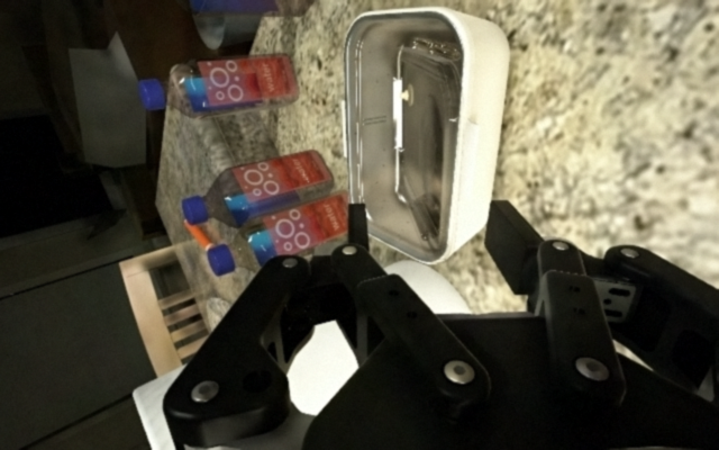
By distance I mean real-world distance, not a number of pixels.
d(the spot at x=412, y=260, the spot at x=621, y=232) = 21 centimeters.
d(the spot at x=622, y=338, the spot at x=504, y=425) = 7 centimeters.
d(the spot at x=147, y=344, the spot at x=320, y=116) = 67 centimeters.
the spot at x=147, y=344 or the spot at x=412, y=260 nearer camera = The spot at x=412, y=260.
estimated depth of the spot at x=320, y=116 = 48 centimeters.
